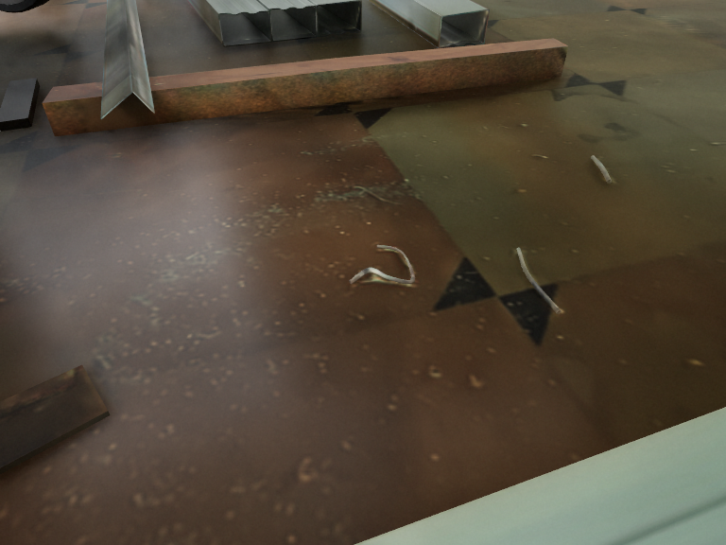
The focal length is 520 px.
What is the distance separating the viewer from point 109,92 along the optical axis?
0.46 metres

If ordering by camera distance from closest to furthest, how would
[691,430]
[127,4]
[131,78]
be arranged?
[691,430] → [131,78] → [127,4]

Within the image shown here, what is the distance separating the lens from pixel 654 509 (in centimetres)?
17.4

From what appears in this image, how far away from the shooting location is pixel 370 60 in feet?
1.87

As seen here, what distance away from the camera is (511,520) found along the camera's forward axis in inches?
6.63

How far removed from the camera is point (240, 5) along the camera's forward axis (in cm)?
73.7

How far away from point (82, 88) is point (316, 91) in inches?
8.90

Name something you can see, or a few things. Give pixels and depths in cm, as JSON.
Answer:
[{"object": "large curled shaving", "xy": [387, 247], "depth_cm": 35.5}, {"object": "long silvery strip", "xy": [128, 70], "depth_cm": 47.4}, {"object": "wooden batten", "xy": [374, 71], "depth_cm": 55.5}, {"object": "black try square", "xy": [16, 114], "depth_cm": 50.3}]

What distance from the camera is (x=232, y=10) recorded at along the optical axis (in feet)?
2.34

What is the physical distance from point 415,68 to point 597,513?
0.50 metres

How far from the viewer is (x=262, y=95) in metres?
0.53

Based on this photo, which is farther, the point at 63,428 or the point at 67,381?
the point at 67,381

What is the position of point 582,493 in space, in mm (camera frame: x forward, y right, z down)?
(176, 75, 75)

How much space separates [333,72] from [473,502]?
0.47 meters

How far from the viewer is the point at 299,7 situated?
733mm

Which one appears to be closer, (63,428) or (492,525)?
(492,525)

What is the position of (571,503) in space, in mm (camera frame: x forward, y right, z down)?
(173, 70, 78)

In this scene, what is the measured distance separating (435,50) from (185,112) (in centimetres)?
28.9
